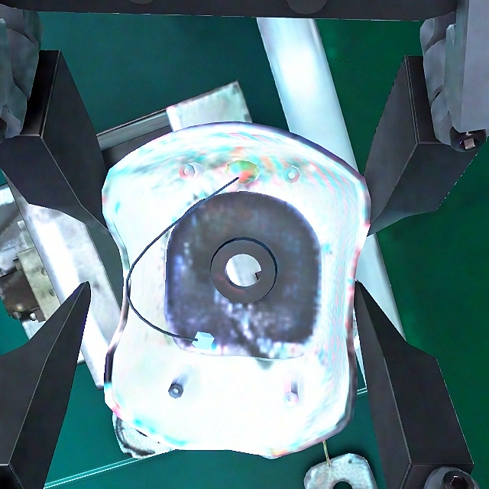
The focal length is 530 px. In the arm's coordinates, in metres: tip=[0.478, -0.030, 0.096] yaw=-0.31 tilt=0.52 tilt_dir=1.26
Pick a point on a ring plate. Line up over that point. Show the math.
Ring plate: at (316, 475)
Going straight down, the gripper lands at: (223, 269)
Offset right in the picture ~ 0.069 m
Offset up in the picture ~ -0.236 m
Picture right, in the arm's axes = (cos(yaw), sin(yaw)) = (cos(-0.31), sin(-0.31)) = (0.952, -0.305)
Picture up, in the arm's axes = (-sin(yaw), cos(yaw)) = (0.305, 0.952)
Move = offset right * picture right + offset up * picture up = 0.069 * (0.952, -0.305) + (-0.236) * (0.305, 0.952) = (-0.006, -0.246) m
New position = tip + move = (0.478, -0.030) + (-0.006, -0.246) = (0.472, -0.276) m
Length of the move = sqrt((-0.006)**2 + (-0.246)**2) = 0.246 m
Lined up before moving (within 0.02 m)? 0.246 >= 0.02, so no
